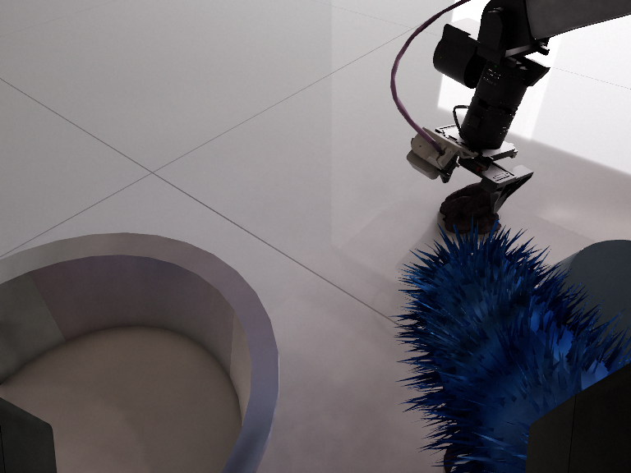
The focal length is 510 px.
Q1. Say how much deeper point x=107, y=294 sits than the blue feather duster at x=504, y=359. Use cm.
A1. About 41.6 cm.

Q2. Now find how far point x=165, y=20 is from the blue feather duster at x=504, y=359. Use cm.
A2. About 143.1 cm.

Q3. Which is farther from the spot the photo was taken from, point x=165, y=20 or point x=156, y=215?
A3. Point x=165, y=20.

